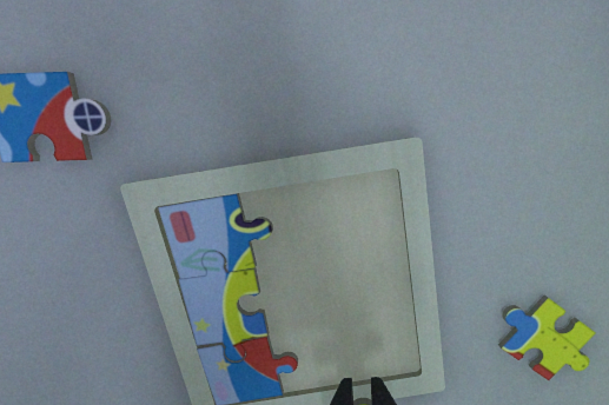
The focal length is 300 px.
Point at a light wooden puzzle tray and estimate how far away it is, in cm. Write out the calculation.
Pixel: (346, 270)
Endpoints: (159, 306), (433, 263)
Span in the image = √((433 - 159)² + (306 - 263)²) = 277 px
Physical span ≈ 10.6 cm
Depth = focal length × physical span / span in the image = 300 × 10.6 / 277 = 11.5 cm
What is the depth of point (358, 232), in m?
0.12
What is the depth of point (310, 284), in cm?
11.9
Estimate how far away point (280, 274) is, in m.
0.12
